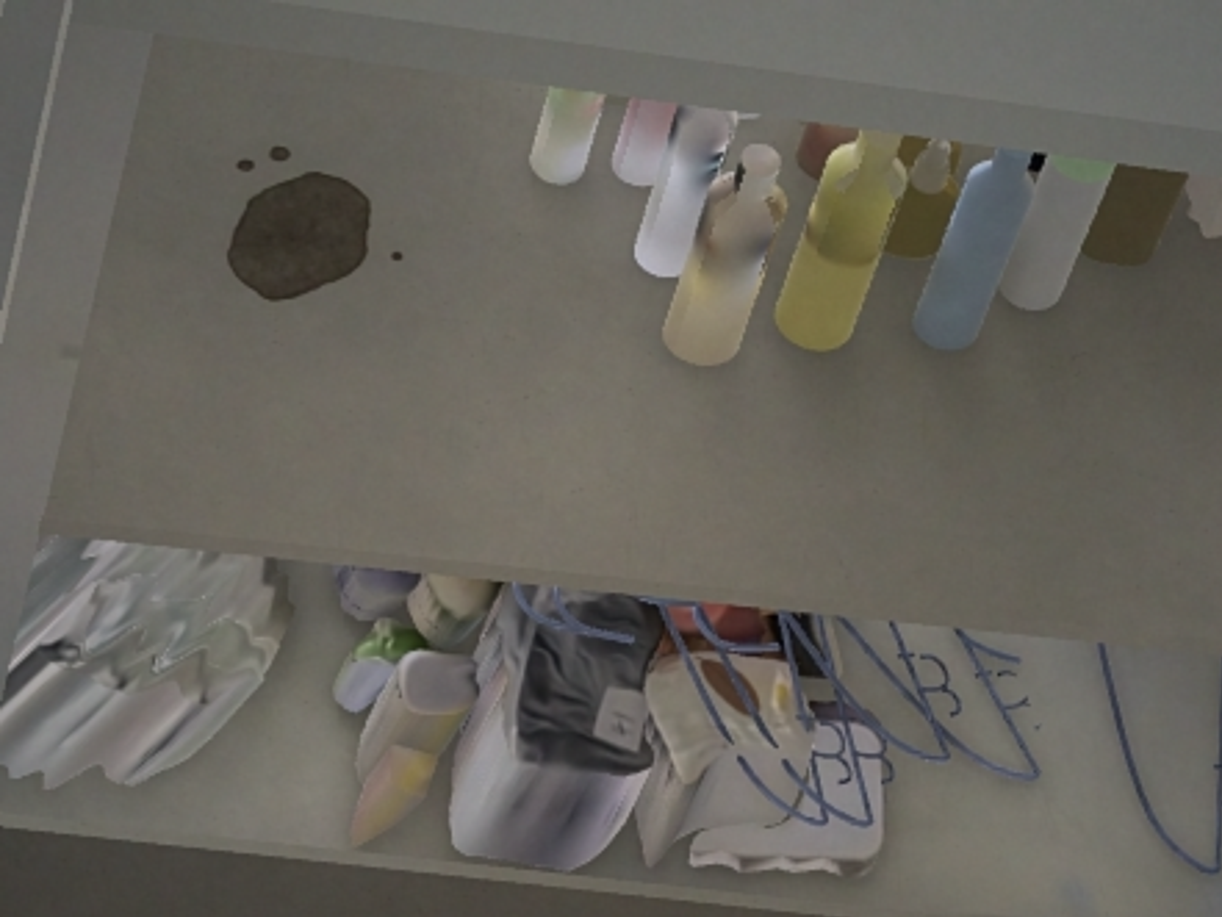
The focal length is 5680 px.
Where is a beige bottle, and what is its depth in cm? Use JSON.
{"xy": [735, 256], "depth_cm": 394.2}
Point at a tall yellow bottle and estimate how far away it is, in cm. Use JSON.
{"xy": [840, 264], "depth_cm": 399.3}
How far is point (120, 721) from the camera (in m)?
4.188
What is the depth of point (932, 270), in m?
4.057
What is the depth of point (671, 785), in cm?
428.9
